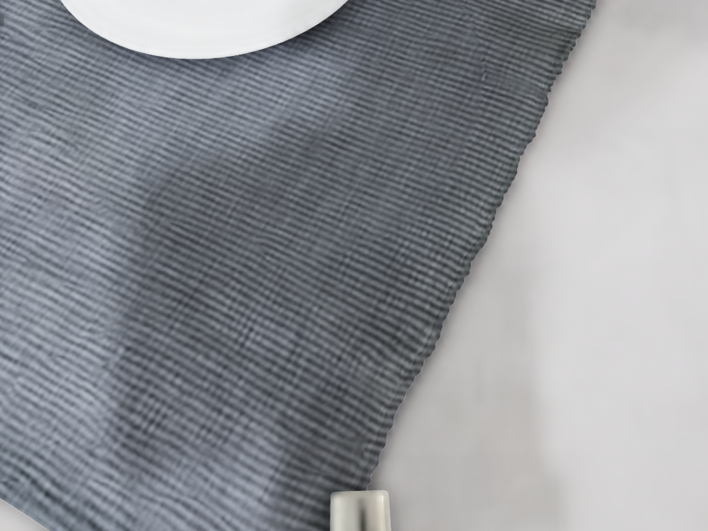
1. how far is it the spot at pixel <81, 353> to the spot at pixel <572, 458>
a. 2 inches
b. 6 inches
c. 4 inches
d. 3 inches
b. 6 inches
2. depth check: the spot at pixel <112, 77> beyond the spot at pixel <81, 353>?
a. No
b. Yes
b. Yes
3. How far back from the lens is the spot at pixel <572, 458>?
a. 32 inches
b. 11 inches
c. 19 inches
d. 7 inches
d. 7 inches
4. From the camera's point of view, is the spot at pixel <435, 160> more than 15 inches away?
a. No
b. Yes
a. No
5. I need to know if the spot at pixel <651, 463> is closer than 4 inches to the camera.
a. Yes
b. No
b. No
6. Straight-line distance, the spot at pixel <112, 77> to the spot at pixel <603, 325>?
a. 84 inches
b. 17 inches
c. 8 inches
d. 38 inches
c. 8 inches
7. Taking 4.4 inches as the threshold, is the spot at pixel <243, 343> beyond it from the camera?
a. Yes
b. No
a. Yes
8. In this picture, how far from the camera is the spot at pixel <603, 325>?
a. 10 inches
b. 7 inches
b. 7 inches
